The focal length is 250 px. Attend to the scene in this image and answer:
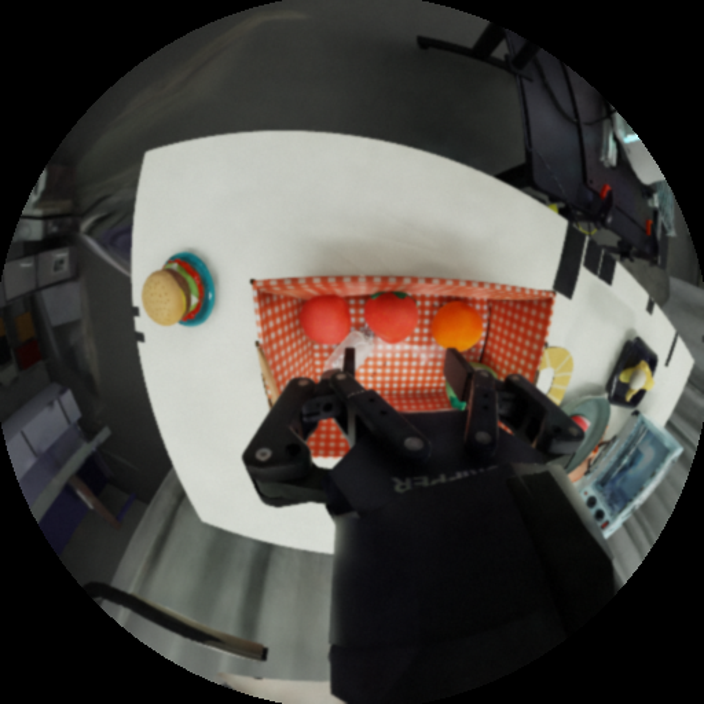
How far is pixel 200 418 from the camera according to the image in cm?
35.9

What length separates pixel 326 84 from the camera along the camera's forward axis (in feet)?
2.097

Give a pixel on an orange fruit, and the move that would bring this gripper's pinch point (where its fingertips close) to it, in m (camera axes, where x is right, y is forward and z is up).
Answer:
[450,325], offset (0.063, 0.058, 0.029)

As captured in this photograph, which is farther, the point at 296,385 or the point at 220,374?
the point at 220,374

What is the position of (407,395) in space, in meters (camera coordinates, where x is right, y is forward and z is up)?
(0.073, 0.314, -0.057)

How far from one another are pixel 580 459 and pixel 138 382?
7.499ft

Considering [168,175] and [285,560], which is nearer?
[168,175]

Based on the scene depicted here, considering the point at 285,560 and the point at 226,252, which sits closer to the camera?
the point at 226,252

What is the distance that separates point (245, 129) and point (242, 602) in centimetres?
181.0

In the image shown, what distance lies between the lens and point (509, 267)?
0.824ft

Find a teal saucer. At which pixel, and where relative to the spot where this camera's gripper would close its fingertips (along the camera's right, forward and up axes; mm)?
(209, 288), offset (-206, 85, 80)

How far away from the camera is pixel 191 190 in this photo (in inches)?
8.60

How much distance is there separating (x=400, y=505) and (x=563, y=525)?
0.107 feet

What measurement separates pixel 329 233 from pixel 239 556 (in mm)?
919

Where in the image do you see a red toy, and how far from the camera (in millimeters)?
(382, 315), 216 millimeters

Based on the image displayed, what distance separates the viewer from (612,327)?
270mm

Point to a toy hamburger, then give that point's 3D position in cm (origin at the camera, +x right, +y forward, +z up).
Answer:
(179, 281), at (-19.2, 22.1, 7.9)

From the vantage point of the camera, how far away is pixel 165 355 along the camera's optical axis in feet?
1.023

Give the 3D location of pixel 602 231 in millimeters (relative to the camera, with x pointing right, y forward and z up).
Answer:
(1525, 805, 731)

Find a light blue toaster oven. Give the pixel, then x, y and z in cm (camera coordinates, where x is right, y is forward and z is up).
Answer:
[593, 494], at (71.5, 38.8, -42.2)

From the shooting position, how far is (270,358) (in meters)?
0.209

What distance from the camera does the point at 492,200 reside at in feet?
0.720
